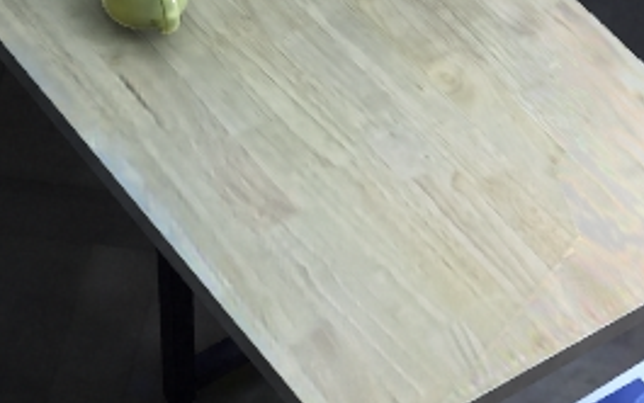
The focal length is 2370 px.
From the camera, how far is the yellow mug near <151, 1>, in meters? It's about 2.30m away.
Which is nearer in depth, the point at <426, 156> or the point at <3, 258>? The point at <426, 156> is nearer the lens.
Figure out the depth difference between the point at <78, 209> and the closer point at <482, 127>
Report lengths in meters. Depth difference is 0.80m.
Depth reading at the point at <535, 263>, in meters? 2.17m, roughly.
